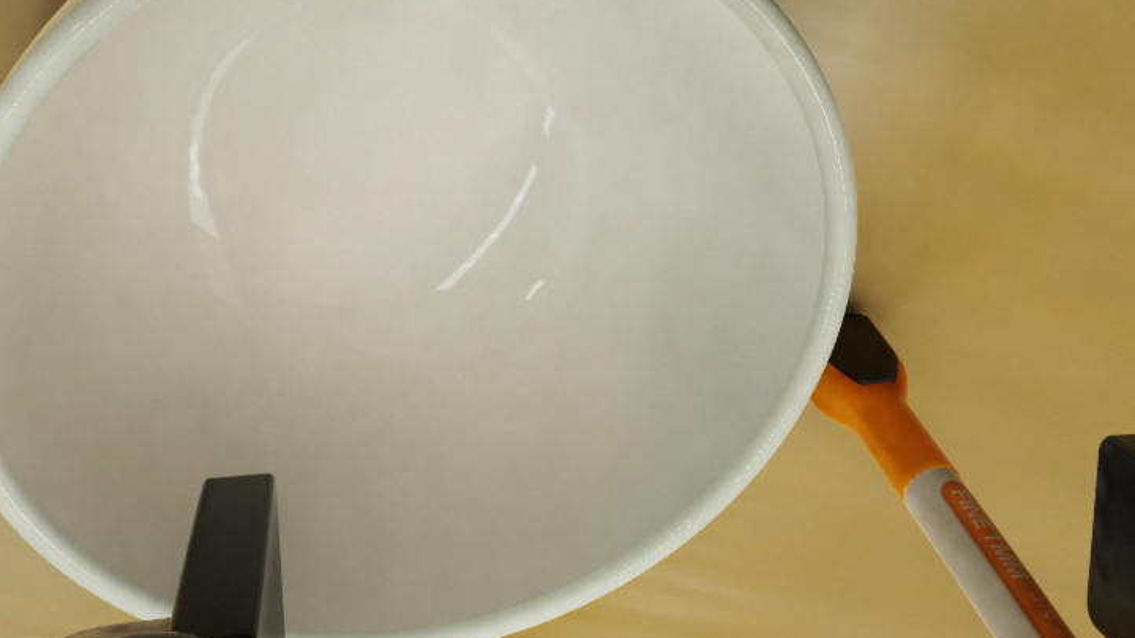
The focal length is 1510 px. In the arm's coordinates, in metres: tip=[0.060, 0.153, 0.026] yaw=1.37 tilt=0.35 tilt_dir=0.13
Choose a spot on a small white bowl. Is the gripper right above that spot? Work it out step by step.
Small white bowl: pixel (575, 127)
Spot straight below the gripper: (477, 91)
Offset right in the picture ≈ 0.017 m
Offset up in the picture ≈ -0.007 m
Picture right, in the arm's axes = (cos(yaw), sin(yaw)) = (cos(1.37), sin(1.37)) = (0.199, 0.980)
Picture up, in the arm's axes = (-sin(yaw), cos(yaw)) = (-0.980, 0.199)
Move = offset right × picture right + offset up × picture up = 0.017 × (0.199, 0.980) + (-0.007) × (-0.980, 0.199) = (0.010, 0.015) m
Goal = tip + move = (0.060, 0.153) + (0.010, 0.015) = (0.070, 0.168) m
Length of the move = √(0.010² + 0.015²) = 0.018 m
Lined up (within 0.02 m)? 0.018 < 0.02, so yes
